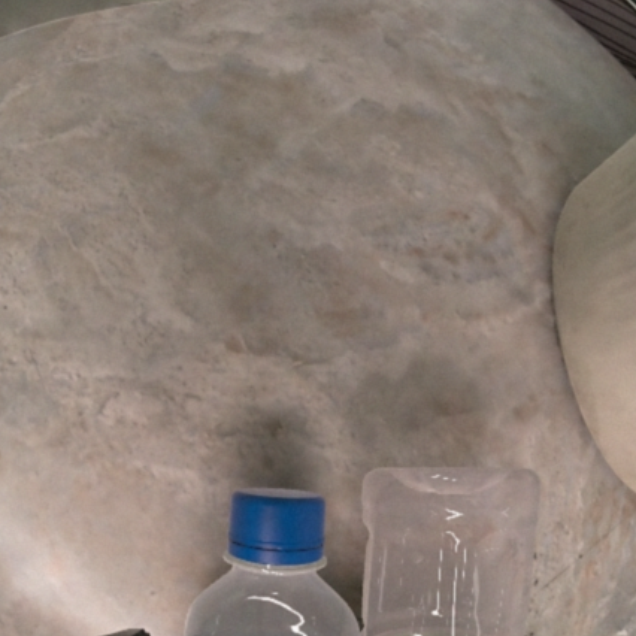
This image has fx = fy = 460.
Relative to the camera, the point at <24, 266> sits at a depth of 16.0 cm.
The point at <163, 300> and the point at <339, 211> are 8.5 cm apart.
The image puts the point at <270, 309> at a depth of 18.0 cm.
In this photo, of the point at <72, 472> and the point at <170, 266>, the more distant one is the point at <170, 266>.
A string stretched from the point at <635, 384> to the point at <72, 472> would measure 22.8 cm.
